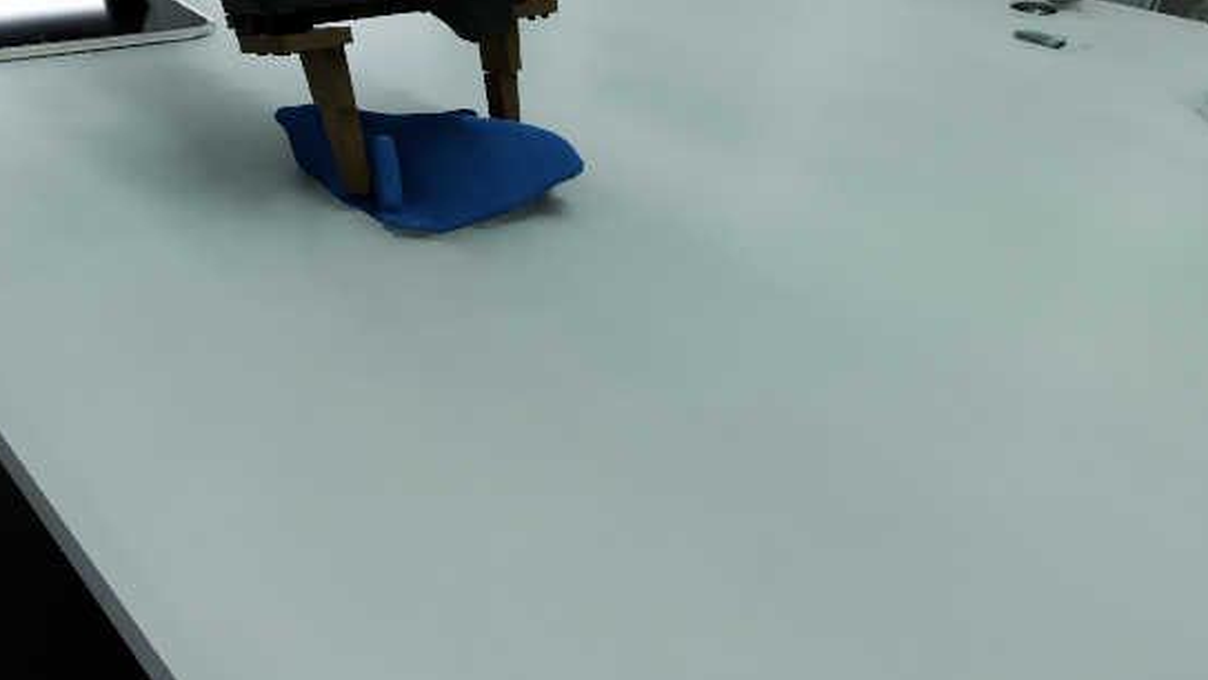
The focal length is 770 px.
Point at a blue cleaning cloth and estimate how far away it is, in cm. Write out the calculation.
Location: (451, 161)
Endpoints: (299, 166), (579, 174)
Apparent span = √((579 - 299)² + (174 - 166)²) = 280 px
True span ≈ 12.2 cm
Depth = focal length · true span / apparent span = 770 · 12.2 / 280 = 33.5 cm
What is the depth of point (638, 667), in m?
0.17
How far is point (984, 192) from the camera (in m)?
0.41
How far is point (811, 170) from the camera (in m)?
0.41
